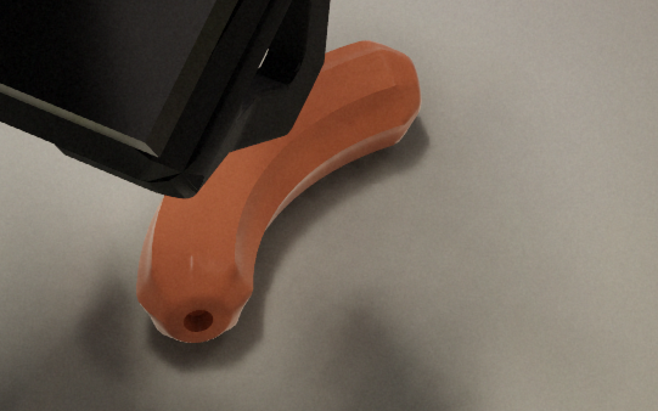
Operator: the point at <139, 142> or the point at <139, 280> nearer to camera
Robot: Going with the point at <139, 142>.
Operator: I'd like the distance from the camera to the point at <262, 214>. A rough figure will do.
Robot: 55 cm.
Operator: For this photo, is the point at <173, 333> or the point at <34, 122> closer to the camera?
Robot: Closer: the point at <34, 122>
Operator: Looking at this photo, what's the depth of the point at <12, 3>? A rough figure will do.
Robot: Depth: 41 cm.
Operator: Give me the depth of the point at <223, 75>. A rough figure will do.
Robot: Around 42 cm.
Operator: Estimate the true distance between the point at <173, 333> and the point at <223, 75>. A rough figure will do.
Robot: Best guess: 12 cm.
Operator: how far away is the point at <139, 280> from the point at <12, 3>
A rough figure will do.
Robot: I get 14 cm.
